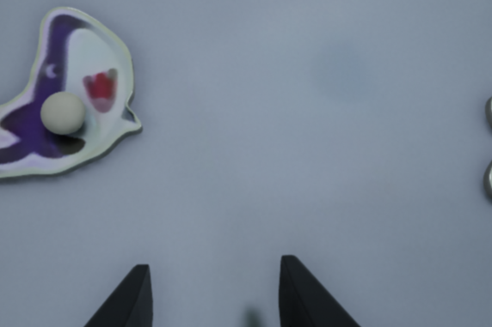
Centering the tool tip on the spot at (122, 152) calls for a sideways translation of 2.8 cm left.
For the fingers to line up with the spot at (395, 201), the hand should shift 5.3 cm right.
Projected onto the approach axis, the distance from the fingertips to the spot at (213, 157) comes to 4.8 cm.
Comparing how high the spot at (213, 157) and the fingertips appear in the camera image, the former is higher.
